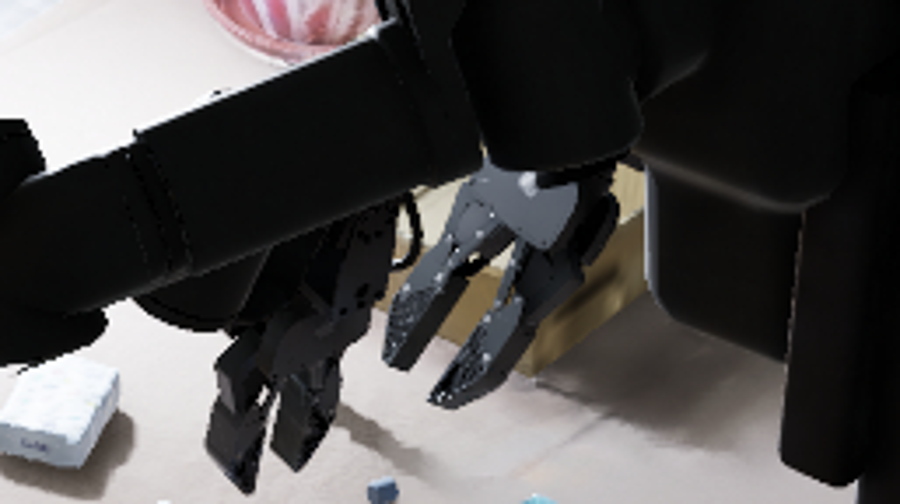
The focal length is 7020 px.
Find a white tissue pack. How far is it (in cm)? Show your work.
Position in the image: (54, 432)
Endpoints: (10, 395), (104, 423)
Apparent size = √((104 − 10)² + (423 − 395)²) = 98 px
Physical size ≈ 6.0 cm
Depth = focal length × physical size / apparent size = 7020 × 6.0 / 98 = 429.8 cm
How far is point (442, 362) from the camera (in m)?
4.435
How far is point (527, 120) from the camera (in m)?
3.722
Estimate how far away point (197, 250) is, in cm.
368.1
